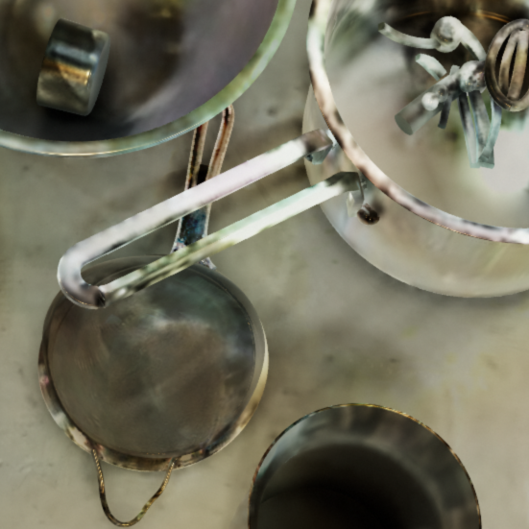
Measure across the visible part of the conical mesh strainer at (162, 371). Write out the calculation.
True span ~ 10.3 cm
Edge pixels: (60, 427), (260, 319)
Span in pixels = sqrt((260 - 60)**2 + (427 - 319)**2) = 227 px
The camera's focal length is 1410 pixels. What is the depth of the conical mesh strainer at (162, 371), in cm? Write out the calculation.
Distance from the camera = focal length * true span / span in pixels = 1410 * 10.3 / 227 = 64.0 cm
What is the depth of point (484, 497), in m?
0.64
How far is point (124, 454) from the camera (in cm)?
62.8
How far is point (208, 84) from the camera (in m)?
0.68
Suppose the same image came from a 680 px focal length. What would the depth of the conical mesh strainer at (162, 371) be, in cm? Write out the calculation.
Distance from the camera = focal length * true span / span in pixels = 680 * 10.3 / 227 = 30.9 cm
